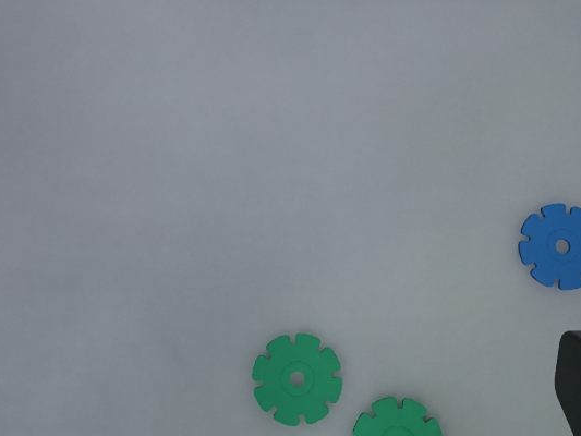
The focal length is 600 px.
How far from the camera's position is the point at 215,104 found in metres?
0.24

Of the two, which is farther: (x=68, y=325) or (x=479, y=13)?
(x=479, y=13)

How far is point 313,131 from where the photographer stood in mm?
237

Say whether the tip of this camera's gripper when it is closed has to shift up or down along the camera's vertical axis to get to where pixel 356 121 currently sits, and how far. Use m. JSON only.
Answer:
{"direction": "up", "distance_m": 0.061}

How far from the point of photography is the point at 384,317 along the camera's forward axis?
227 mm

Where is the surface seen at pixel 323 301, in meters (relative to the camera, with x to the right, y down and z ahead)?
(0.012, 0.031, 0.227)

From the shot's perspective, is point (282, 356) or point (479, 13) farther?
point (479, 13)

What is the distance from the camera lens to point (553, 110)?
24.0cm

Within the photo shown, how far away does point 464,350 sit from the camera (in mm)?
225

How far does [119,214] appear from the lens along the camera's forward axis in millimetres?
231

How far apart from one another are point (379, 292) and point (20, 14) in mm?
181

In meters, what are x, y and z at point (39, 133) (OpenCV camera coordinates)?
(-0.098, -0.033, 0.236)

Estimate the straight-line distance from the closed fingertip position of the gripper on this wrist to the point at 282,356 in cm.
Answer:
13.3

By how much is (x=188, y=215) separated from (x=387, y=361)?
0.306ft

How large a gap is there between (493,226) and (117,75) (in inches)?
6.25

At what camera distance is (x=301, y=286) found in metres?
0.23

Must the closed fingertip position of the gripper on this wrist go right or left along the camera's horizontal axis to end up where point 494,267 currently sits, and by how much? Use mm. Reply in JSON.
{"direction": "right", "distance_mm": 80}

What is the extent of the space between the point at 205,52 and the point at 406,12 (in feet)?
0.27

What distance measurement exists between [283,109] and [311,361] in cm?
9.8

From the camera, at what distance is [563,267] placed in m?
0.23

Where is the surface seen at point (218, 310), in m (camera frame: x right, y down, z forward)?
(-0.027, 0.035, 0.226)

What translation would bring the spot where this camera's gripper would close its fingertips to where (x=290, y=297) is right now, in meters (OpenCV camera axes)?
(0.002, 0.007, 0.135)

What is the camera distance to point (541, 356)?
225mm

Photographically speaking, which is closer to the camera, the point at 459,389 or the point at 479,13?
the point at 459,389

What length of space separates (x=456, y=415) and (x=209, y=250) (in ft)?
0.36
